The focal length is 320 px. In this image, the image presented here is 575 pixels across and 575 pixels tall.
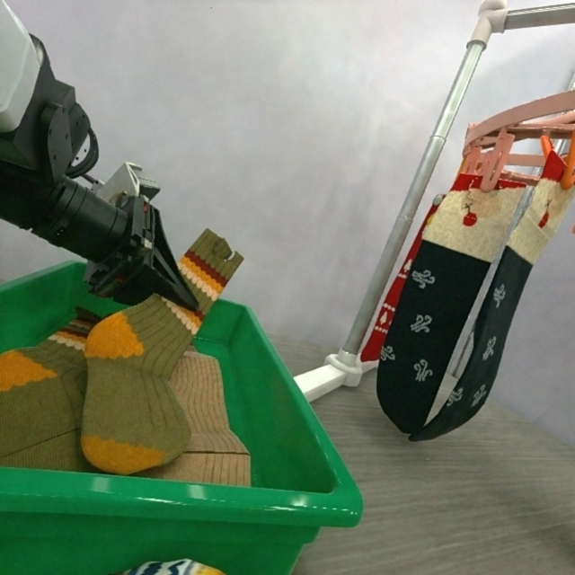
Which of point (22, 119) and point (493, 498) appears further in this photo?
point (493, 498)

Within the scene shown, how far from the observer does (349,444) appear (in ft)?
1.057

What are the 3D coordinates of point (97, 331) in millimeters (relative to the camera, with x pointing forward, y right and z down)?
(252, -151, 35)

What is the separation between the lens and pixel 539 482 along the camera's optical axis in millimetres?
383

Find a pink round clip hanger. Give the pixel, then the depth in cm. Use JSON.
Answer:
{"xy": [490, 129], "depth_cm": 33.9}

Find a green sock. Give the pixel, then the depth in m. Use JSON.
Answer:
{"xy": [114, 412], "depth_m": 0.201}

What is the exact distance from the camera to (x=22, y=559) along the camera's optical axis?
12.2 centimetres

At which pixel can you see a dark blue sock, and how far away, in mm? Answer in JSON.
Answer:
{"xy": [442, 270], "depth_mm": 346}

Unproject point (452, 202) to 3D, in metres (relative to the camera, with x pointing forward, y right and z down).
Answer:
(0.346, 0.180, -0.093)

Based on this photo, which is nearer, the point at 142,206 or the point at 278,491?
the point at 278,491

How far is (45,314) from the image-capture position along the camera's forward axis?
0.333m

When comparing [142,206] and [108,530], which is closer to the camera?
[108,530]

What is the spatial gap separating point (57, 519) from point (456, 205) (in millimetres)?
393

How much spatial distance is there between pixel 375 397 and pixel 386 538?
0.850 feet

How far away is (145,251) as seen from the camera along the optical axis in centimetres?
28.1

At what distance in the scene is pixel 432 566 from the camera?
0.210m

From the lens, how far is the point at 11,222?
0.824ft

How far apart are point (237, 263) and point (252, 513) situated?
0.310 meters

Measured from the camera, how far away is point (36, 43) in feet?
0.558

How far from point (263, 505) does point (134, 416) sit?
114mm
